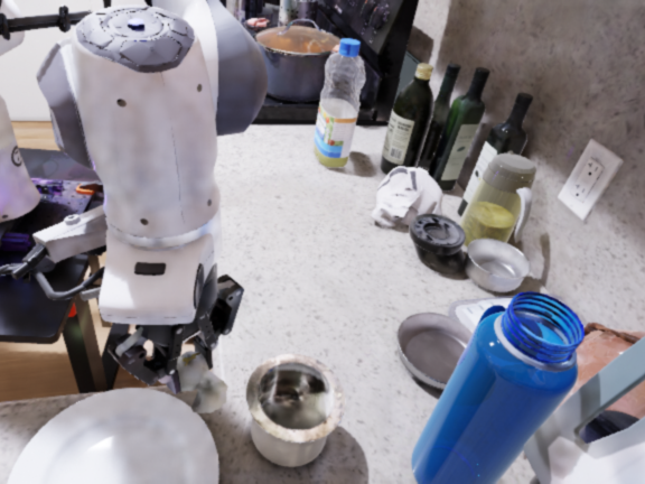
Range to the green tall bottle at (x=465, y=126)?
Answer:
1.020 m.
How long would a straight line from the metal cup at (x=286, y=400) to point (x=474, y=91) be?
Answer:
0.718 m.
Please report the distance between the lens and the garlic at (x=193, y=369).
Answer:
0.477 m.
Measure the straight-line distance from the dark bottle at (x=402, y=151) to the garlic at (x=193, y=369).
Answer:
0.766 m.
Say the depth of the dark bottle at (x=402, y=151).
Answer:
1.094 m.
